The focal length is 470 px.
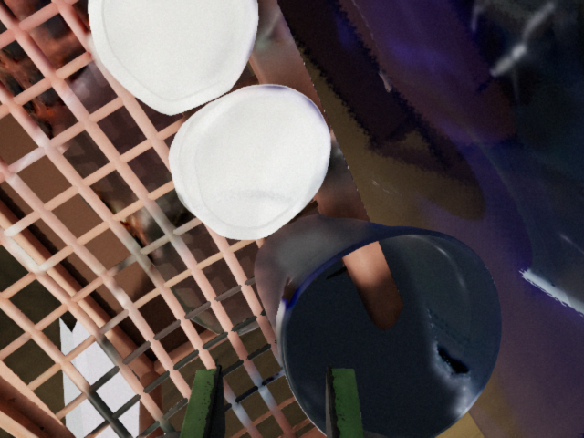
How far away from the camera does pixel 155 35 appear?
0.160 metres

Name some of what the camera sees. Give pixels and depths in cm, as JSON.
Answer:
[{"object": "white pot", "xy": [236, 182], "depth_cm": 18.4}]

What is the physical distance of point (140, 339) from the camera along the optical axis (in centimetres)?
39.3

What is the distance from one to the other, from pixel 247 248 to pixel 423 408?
116mm

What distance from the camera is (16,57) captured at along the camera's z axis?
0.646ft

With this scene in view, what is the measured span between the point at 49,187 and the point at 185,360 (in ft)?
0.608

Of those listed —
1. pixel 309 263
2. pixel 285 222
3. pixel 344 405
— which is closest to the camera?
pixel 344 405

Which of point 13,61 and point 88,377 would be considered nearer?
point 13,61

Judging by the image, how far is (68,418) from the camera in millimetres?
353

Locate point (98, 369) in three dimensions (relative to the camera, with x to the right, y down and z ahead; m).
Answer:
(-0.191, 0.148, 0.458)

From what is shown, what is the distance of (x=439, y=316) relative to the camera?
0.219 meters

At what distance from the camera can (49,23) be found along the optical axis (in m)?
0.197

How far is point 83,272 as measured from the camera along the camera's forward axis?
0.364m

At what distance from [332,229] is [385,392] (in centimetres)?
8.3

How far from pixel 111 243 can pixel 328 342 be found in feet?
0.661

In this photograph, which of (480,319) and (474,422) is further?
(474,422)

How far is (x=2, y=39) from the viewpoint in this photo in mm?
178

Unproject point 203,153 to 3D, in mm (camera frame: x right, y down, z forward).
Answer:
(-33, -25, 177)
